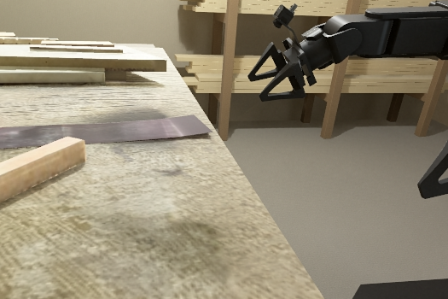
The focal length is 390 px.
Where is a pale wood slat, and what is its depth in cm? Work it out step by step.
Pixel: (33, 47)
Endpoints: (30, 48), (122, 49)
Size in the image = sqrt((122 - 30)^2 + (49 - 48)^2) = 92 px
Actual size: about 19.6 cm
Distance from the camera = focal length * actual size / size in the image = 390 * 19.6 / 92 = 83.1 cm
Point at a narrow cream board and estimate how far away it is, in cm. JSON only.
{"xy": [4, 74], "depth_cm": 77.4}
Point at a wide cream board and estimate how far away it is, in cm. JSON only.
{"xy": [134, 57], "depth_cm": 83.7}
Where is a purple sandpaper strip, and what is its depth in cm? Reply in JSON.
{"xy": [175, 126], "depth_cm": 59.4}
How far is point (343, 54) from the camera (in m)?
0.70
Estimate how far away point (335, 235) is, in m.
1.77
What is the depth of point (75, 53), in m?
0.85
